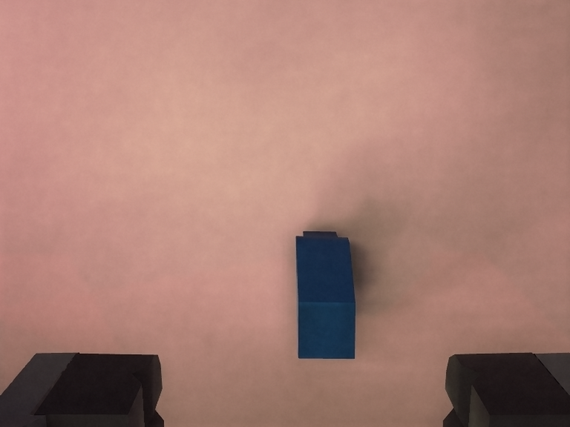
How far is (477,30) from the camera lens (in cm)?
11.8

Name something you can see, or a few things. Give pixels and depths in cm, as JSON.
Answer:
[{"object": "blue small block", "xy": [318, 288], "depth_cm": 10.6}]

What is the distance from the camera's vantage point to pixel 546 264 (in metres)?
0.128

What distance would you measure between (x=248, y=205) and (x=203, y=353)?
0.104 ft

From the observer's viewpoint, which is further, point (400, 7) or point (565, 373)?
point (400, 7)

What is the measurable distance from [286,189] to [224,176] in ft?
0.039

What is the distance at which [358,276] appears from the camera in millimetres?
129

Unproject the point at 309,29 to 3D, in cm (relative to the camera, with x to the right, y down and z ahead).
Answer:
(0.4, -3.3, 11.8)

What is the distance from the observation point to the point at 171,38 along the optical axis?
119 millimetres

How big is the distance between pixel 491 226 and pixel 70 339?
0.278 feet

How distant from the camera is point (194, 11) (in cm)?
11.7

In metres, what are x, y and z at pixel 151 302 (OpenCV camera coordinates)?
(-0.026, 0.017, 0.131)

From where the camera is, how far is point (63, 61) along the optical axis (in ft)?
0.393

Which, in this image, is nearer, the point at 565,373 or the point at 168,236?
the point at 565,373

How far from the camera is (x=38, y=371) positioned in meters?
0.075

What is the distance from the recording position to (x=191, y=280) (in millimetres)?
130
